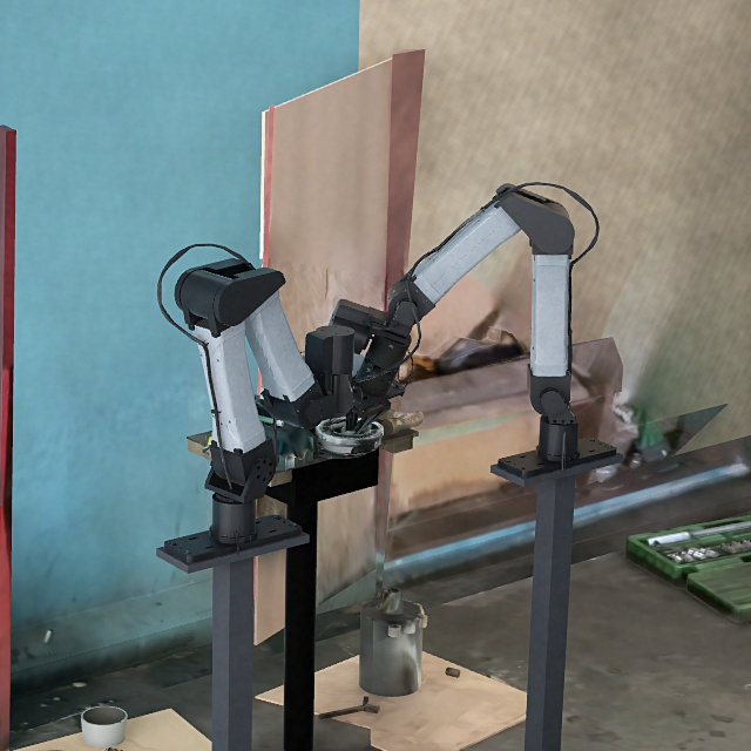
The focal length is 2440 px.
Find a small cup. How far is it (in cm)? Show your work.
Location: (109, 723)
Endpoints: (82, 726), (126, 726)
Span in pixels = 126 − 82 = 44 px
Actual span ≈ 7.4 cm
Distance from the camera = focal length × actual span ÷ span in pixels = 2440 × 7.4 ÷ 44 = 410.4 cm
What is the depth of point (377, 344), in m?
3.765
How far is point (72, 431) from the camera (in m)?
4.374
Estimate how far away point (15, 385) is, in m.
4.274
